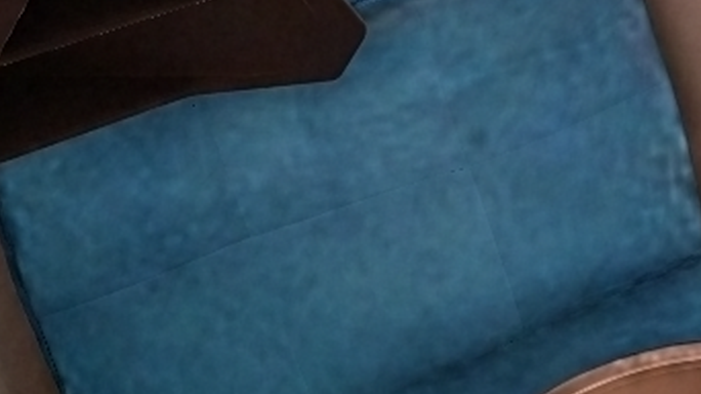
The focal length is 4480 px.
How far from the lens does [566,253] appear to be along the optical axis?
29.16 inches

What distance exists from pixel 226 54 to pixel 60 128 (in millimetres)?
32

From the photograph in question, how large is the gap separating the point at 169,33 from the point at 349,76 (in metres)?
0.057

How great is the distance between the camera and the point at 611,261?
0.744 metres

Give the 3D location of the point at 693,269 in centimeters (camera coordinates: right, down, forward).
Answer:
(5.7, 1.2, 74.7)

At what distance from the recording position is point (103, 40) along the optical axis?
26.18 inches

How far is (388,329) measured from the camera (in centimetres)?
73.9

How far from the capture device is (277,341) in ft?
2.417

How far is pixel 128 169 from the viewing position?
721 mm

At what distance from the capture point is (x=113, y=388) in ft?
2.405

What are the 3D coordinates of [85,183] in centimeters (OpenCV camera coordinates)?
(-4.3, -0.2, 72.1)

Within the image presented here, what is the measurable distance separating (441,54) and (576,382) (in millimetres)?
58

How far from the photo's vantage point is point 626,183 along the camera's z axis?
0.739m

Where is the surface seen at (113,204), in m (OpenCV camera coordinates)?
(-0.038, 0.001, 0.723)

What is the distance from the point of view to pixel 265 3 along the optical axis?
2.204 ft
